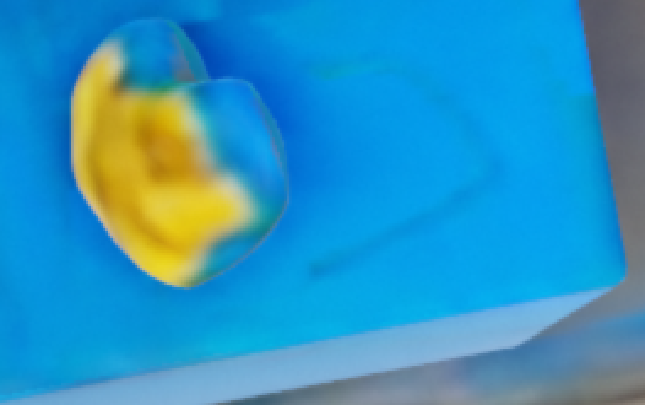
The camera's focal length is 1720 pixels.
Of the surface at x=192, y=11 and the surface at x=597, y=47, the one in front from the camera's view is the surface at x=192, y=11.
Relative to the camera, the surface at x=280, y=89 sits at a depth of 61.2cm.
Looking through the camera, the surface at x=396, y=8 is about 62.0cm away.
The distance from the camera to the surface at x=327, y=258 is 60.3cm.
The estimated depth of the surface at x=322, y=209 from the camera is 60.6cm.
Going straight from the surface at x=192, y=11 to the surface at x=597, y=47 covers 25.5cm.
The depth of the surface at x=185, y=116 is 55.0cm.
